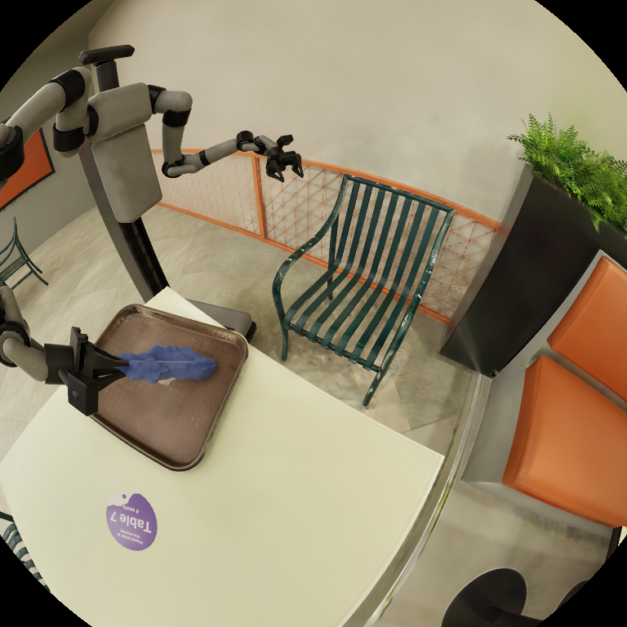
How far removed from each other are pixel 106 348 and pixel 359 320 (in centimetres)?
88.6

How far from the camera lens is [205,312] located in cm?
132.2

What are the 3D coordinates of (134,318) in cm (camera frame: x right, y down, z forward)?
(-48.0, 1.4, 59.7)

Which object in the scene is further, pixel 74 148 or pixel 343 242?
pixel 343 242

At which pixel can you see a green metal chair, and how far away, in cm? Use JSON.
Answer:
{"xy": [367, 365], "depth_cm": 94.5}

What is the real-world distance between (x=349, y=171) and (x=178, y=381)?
4.254 feet

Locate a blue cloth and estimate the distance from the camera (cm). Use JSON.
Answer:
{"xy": [195, 364], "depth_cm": 45.5}

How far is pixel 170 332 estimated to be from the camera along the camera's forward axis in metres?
0.572

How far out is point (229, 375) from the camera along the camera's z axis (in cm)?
50.8

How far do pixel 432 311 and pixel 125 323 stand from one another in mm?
1614

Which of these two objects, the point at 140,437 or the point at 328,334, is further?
the point at 328,334

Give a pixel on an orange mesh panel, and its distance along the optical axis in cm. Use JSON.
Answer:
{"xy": [286, 248], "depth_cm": 198.0}

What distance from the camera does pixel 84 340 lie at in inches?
10.08

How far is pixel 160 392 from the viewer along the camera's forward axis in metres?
0.471

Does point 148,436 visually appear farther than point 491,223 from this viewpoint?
No

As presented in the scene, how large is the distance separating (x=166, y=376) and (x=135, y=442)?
16.5 centimetres

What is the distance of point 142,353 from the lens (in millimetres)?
398

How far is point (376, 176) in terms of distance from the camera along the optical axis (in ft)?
4.026

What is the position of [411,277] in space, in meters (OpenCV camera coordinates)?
(0.445, -0.164, 1.133)

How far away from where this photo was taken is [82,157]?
1.640 feet
